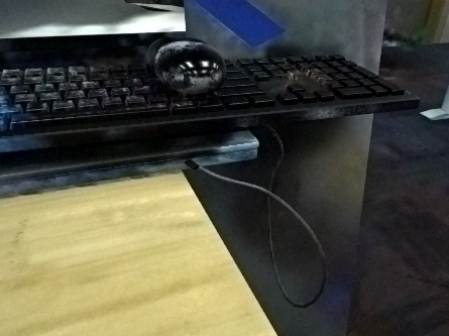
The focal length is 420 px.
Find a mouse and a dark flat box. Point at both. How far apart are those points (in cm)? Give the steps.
Mouse: pixel (177, 62), depth ≈ 33.5 cm
Dark flat box: pixel (229, 145), depth ≈ 34.4 cm
Difference across the image ≈ 7.9 cm
Depth difference = 34.4 − 33.5 = 0.9 cm
Distance = √(difference across the image² + depth difference²) = √(7.9² + 0.9²) = 8.0 cm
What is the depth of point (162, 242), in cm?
26.5
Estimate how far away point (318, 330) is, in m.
0.903
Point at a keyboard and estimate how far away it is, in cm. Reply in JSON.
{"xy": [108, 100], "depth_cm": 33.9}
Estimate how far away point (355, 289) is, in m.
1.258
